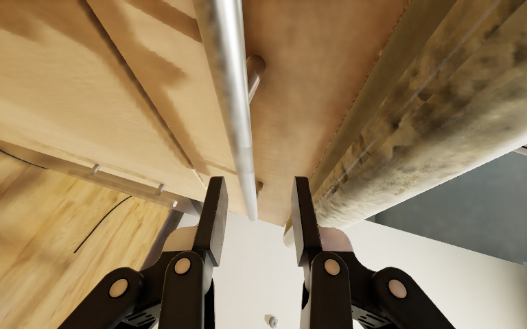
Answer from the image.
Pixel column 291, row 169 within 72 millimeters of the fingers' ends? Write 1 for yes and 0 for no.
1
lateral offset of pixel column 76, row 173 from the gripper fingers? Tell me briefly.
Roughly 312 millimeters to the left.
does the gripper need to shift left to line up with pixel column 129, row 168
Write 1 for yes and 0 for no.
1
